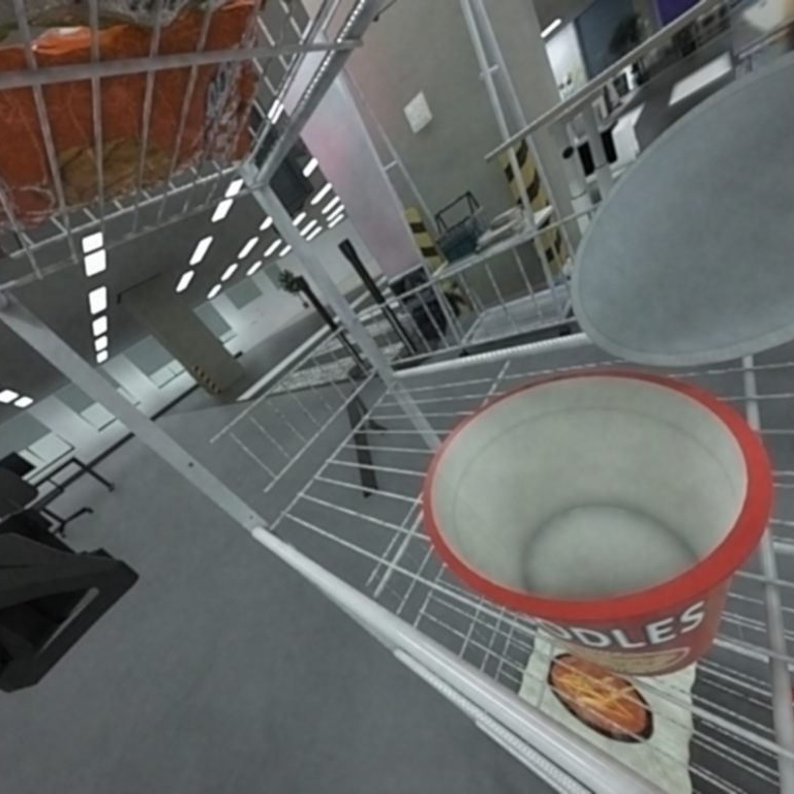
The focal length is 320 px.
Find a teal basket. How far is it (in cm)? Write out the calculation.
Position in the image: (469, 226)
Opposite edges: (438, 244), (483, 212)
Size in pixels = sqrt((483 - 438)^2 + (244 - 212)^2) = 55 px
Actual size ≈ 25.9 cm
Distance = focal length * actual size / size in pixels = 320 * 25.9 / 55 = 150.7 cm
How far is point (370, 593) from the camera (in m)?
0.90
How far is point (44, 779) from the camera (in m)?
1.04
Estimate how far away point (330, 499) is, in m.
1.39
